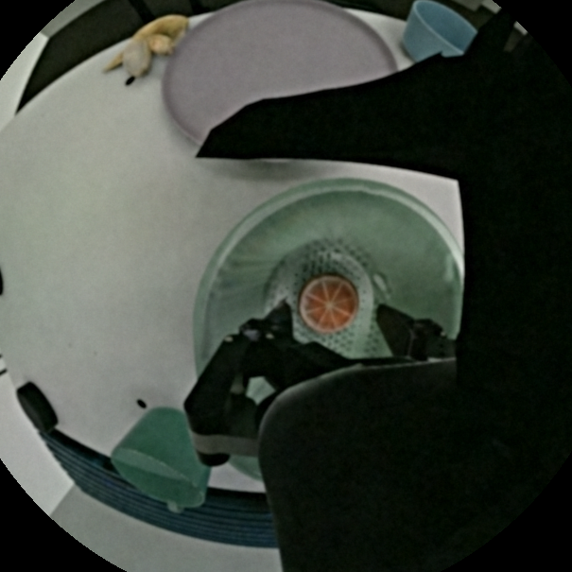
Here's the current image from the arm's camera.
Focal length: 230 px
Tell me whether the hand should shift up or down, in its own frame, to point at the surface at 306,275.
up

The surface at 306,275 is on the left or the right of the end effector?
left

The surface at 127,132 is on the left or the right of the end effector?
left

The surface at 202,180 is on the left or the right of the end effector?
left

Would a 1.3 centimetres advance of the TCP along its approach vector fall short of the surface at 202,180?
Yes.

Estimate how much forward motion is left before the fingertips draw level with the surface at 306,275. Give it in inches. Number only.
0.9

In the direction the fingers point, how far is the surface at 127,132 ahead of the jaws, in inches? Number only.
1.0

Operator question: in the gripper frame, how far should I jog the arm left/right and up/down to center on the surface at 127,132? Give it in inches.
left: 9.0 / up: 7.7

